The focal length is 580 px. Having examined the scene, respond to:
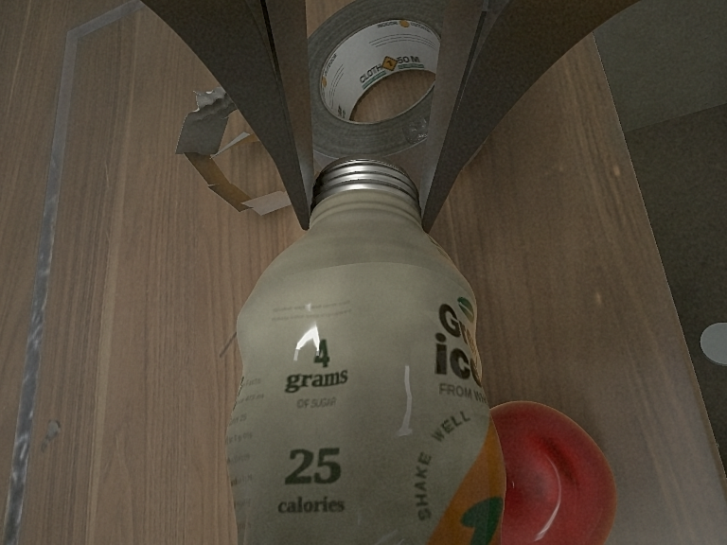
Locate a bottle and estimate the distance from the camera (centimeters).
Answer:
[406, 433], 12.7 centimeters

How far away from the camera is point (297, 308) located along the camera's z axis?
147mm

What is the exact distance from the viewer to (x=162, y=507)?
388 millimetres

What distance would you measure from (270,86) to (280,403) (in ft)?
0.243

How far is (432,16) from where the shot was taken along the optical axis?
36.5 cm

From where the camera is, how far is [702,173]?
1.156 metres

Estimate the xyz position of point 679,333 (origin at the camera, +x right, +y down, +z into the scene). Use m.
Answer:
(0.162, 0.031, 0.298)

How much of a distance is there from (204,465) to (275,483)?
28.3cm

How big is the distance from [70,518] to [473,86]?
0.430 metres

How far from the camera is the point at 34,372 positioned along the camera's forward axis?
1.570 feet

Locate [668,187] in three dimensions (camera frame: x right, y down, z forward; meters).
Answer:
(0.617, -0.171, 1.173)

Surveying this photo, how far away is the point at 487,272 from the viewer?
0.350 meters

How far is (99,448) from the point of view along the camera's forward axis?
16.74 inches

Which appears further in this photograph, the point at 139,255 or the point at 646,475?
the point at 139,255

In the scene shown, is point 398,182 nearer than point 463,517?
No

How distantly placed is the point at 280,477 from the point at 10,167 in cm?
59.2

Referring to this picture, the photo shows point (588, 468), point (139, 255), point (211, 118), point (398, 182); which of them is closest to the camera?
point (398, 182)

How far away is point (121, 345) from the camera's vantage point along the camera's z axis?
1.475 ft
